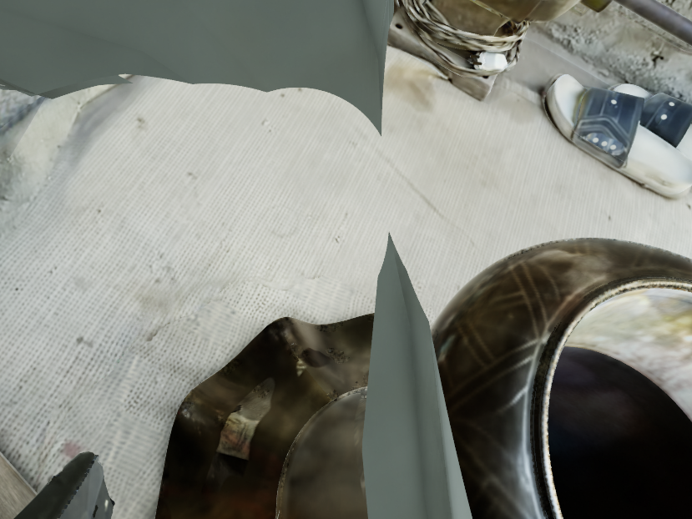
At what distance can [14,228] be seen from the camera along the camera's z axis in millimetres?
482

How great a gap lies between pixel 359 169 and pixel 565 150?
0.31 metres

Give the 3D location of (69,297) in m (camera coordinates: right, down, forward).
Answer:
(-0.257, 0.035, 0.468)

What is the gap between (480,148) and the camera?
28.19 inches

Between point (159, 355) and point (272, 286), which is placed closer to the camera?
point (159, 355)

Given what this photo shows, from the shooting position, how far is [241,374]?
0.48 meters

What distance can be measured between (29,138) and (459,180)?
49.6 centimetres

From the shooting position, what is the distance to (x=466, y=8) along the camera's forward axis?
0.71m

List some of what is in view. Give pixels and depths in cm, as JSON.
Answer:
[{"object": "bench grinder", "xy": [449, 12], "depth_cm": 72.7}]

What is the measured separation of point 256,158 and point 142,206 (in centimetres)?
14.3

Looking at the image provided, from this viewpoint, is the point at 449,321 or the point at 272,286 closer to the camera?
the point at 449,321

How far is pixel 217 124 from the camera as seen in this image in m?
0.61

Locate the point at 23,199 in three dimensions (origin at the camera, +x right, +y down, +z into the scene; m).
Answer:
(-0.319, -0.060, 0.498)

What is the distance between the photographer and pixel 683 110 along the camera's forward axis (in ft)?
2.62

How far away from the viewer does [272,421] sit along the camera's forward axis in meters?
0.42

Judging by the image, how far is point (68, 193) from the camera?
514 mm

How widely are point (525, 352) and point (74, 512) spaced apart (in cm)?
13.2

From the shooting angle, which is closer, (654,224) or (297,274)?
(297,274)
